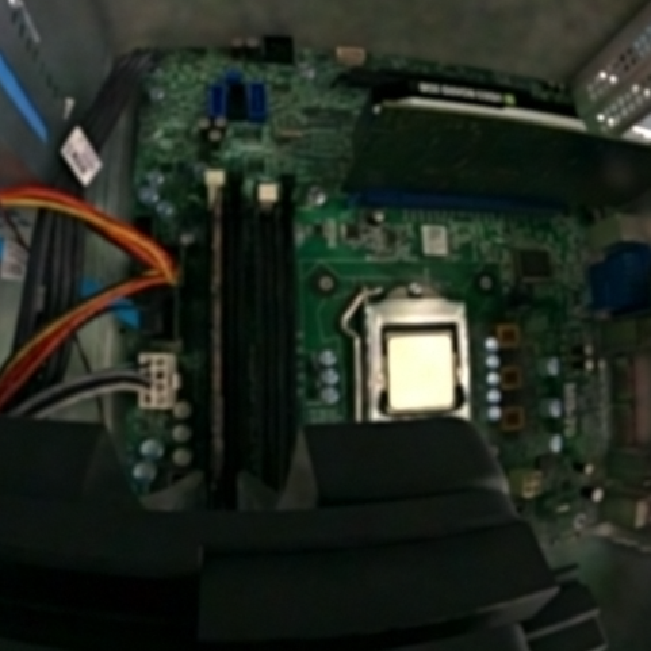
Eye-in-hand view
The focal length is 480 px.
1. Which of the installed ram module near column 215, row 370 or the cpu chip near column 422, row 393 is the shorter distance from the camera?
the installed ram module
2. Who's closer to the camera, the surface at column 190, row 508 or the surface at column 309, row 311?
the surface at column 190, row 508
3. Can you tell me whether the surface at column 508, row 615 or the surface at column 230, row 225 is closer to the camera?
the surface at column 508, row 615
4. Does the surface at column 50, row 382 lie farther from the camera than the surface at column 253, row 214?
no
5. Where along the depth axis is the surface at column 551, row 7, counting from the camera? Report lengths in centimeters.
approx. 18.1 centimetres
